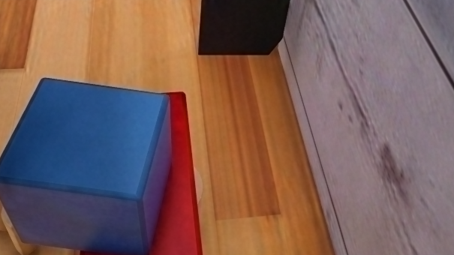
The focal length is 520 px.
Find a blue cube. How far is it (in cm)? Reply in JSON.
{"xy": [114, 187], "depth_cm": 10.5}
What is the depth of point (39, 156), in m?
0.108
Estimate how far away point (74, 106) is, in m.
0.118
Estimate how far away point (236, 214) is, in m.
0.233
